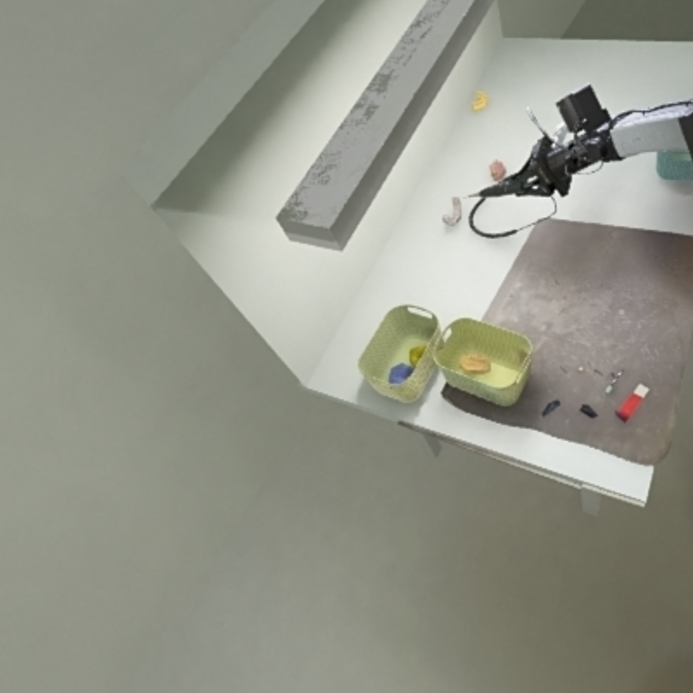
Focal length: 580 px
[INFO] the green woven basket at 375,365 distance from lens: 1110 millimeters
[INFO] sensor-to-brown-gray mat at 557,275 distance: 1110 millimeters
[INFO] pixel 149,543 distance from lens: 1675 millimeters
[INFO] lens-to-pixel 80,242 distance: 1262 millimeters
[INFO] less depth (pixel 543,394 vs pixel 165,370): pixel 543,394
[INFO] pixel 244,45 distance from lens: 868 millimeters
